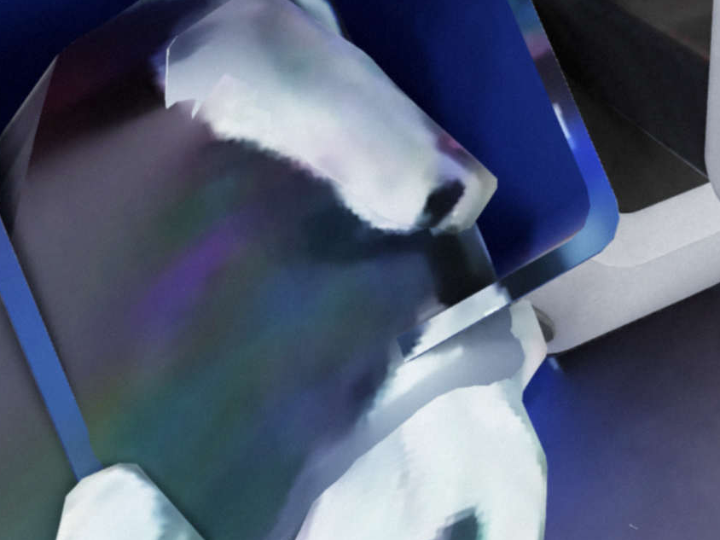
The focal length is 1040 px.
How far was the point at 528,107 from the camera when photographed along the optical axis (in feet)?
2.844

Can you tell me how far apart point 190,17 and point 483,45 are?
256 millimetres

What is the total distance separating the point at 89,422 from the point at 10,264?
127 millimetres

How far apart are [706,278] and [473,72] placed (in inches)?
21.13

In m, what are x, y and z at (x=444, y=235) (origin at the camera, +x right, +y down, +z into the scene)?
(0.067, -0.027, 0.828)

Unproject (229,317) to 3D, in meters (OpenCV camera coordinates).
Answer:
(-0.095, 0.035, 0.753)

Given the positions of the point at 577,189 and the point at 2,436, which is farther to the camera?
the point at 577,189

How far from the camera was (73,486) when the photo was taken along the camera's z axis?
72.6cm

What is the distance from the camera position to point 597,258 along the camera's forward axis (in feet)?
3.927

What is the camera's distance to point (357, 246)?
790mm

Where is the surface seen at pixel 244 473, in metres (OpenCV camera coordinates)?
(-0.082, 0.144, 0.734)

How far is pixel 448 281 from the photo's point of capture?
2.668ft

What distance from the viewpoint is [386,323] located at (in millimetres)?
779

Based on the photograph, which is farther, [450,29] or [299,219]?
[450,29]

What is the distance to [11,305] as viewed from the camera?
0.737 metres

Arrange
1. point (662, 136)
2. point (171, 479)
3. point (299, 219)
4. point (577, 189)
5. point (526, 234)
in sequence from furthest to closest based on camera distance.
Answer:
point (662, 136) > point (526, 234) > point (577, 189) > point (299, 219) > point (171, 479)

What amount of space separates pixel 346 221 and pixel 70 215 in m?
0.207

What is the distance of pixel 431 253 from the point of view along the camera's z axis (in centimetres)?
81.5

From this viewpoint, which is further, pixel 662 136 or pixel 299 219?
pixel 662 136

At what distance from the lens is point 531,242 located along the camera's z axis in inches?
36.48

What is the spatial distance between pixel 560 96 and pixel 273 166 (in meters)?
0.239

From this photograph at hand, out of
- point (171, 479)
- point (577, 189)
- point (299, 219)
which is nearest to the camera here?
point (171, 479)

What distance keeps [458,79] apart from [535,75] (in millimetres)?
129
